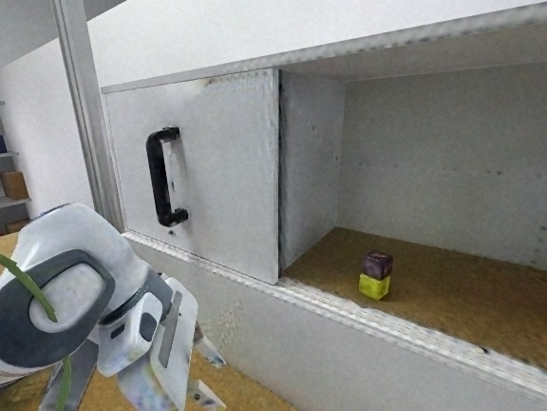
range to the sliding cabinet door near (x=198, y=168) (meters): 0.554
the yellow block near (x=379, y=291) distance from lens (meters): 0.486
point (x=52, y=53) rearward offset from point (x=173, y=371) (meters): 1.155
